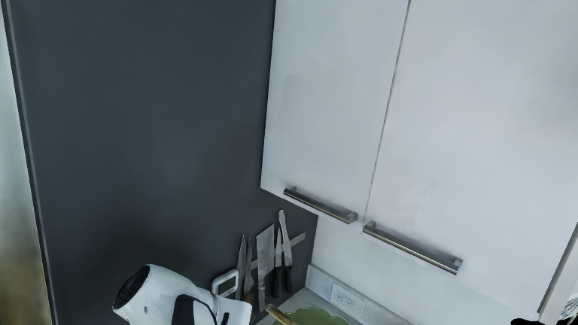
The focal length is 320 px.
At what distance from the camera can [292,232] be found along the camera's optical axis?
1.03 metres

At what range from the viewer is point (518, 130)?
1.471 feet

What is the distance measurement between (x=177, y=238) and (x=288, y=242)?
1.386 feet

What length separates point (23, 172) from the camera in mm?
455

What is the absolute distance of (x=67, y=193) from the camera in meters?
0.49

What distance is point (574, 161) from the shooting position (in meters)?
0.41

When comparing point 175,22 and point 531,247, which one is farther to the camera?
point 175,22

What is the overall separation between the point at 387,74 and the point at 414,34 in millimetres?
74

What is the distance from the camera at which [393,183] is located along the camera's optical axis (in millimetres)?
582

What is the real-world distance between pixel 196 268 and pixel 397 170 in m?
0.51

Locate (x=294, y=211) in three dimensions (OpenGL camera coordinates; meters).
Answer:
(0.018, -0.156, -1.002)

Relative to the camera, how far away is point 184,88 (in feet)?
1.92

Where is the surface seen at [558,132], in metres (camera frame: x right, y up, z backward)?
(0.358, 0.039, -0.421)

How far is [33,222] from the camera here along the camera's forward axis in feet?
1.58

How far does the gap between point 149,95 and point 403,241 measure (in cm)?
50.8

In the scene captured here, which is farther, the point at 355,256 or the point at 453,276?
the point at 355,256

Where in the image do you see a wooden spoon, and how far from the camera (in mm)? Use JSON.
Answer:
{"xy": [280, 317], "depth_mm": 751}

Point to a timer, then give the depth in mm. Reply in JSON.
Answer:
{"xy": [229, 286], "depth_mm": 815}

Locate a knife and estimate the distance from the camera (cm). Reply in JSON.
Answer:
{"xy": [275, 294], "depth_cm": 102.6}

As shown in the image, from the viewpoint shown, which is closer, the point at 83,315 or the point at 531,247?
the point at 531,247
